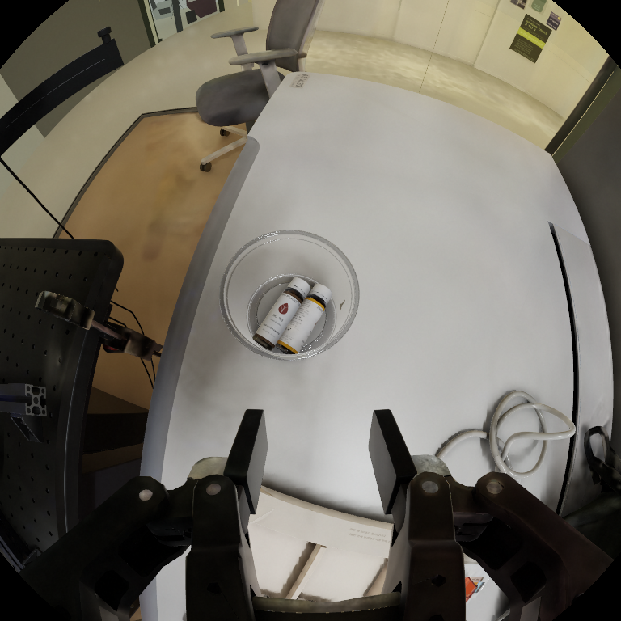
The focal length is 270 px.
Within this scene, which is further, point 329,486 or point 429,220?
point 429,220

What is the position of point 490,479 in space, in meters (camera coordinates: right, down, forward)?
(0.050, 0.047, 0.054)

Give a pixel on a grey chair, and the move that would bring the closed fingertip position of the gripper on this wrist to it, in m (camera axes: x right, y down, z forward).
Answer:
[291, 52], offset (-0.068, -0.929, 0.523)

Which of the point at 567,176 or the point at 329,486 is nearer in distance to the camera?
the point at 329,486

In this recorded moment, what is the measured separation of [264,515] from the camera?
0.199m

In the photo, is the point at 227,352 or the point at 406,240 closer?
the point at 227,352

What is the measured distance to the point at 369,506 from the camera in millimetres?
230

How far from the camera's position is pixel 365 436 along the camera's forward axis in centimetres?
25.6

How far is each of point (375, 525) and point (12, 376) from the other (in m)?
0.444

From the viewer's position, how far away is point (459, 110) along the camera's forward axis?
477 mm

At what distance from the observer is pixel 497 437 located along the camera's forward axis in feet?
0.834

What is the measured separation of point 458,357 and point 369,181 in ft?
0.893

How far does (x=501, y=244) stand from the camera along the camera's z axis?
0.343 m

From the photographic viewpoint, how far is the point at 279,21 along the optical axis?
0.738 meters

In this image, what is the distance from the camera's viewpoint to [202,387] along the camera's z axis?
10.39 inches

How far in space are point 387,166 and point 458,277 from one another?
0.208 metres

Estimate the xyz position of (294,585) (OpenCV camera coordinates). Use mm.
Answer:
(-17, 297, 184)

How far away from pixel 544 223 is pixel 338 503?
58.4 cm
